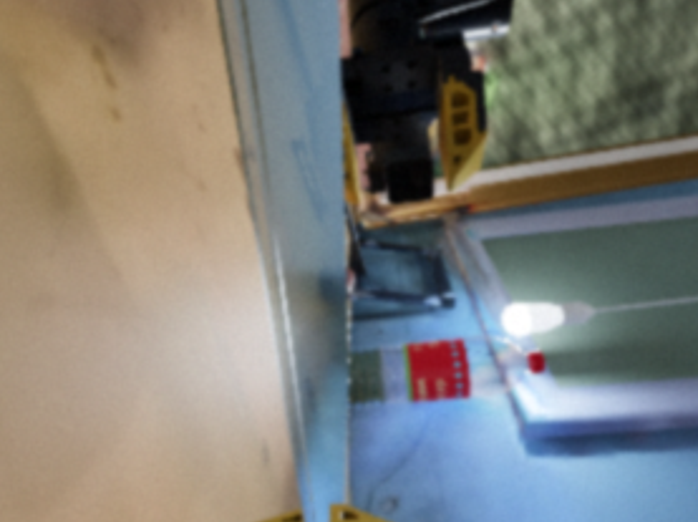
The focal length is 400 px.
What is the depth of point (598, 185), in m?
1.175
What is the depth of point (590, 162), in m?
1.151
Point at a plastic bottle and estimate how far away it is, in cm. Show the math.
Location: (369, 374)
Edge pixels: (442, 340), (447, 400)
Span in the image = √((447 - 442)² + (400 - 340)²) = 60 px
Physical span ≈ 7.7 cm
Depth = focal length × physical span / span in the image = 400 × 7.7 / 60 = 51.3 cm
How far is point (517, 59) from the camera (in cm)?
101.8
